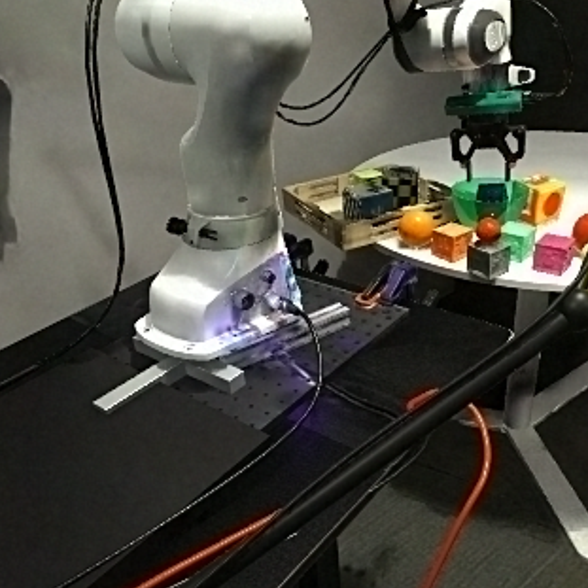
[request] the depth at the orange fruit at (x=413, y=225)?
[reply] 1200 mm.
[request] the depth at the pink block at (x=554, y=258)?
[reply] 1078 mm.
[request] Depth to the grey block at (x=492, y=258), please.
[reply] 1079 mm.
